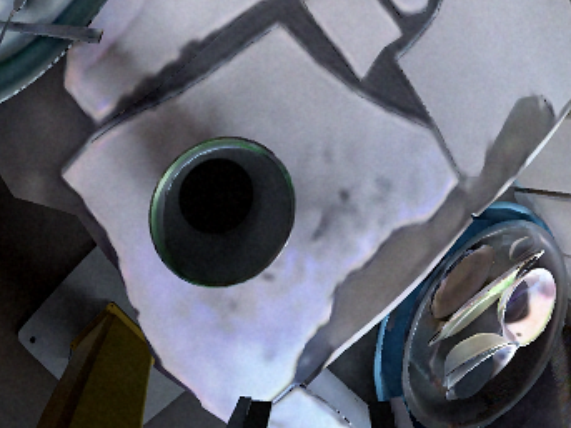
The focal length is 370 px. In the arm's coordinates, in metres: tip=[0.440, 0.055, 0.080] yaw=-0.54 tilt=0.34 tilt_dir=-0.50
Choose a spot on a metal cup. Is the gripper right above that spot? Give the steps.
Metal cup: pixel (230, 230)
Where the gripper would land: (252, 286)
Error right in the image ≈ -0.015 m
Error up in the image ≈ 0.045 m
Image right, in the arm's axes = (cos(yaw), sin(yaw)) = (cos(-0.54), sin(-0.54)) = (0.858, -0.514)
Image up, in the arm's axes = (-sin(yaw), cos(yaw)) = (0.514, 0.858)
Move = error right * image right + error up * image up = -0.015 * (0.858, -0.514) + 0.045 * (0.514, 0.858) = (0.010, 0.046) m
New position = tip + move = (0.440, 0.055) + (0.010, 0.046) = (0.450, 0.101) m
Length of the move = sqrt(0.010^2 + 0.046^2) = 0.047 m
Lined up (within 0.02 m)? 0.047 >= 0.02, so no
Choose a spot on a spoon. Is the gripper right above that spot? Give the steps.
Spoon: pixel (20, 0)
Where the gripper would land: (252, 286)
Error right in the image ≈ -0.176 m
Error up in the image ≈ 0.218 m
Image right, in the arm's axes = (cos(yaw), sin(yaw)) = (cos(-0.54), sin(-0.54)) = (0.858, -0.514)
Image up, in the arm's axes = (-sin(yaw), cos(yaw)) = (0.514, 0.858)
Move = error right * image right + error up * image up = -0.176 * (0.858, -0.514) + 0.218 * (0.514, 0.858) = (-0.039, 0.278) m
New position = tip + move = (0.440, 0.055) + (-0.039, 0.278) = (0.401, 0.333) m
Length of the move = sqrt((-0.039)^2 + 0.278^2) = 0.281 m
Lined up (within 0.02 m)? 0.281 >= 0.02, so no
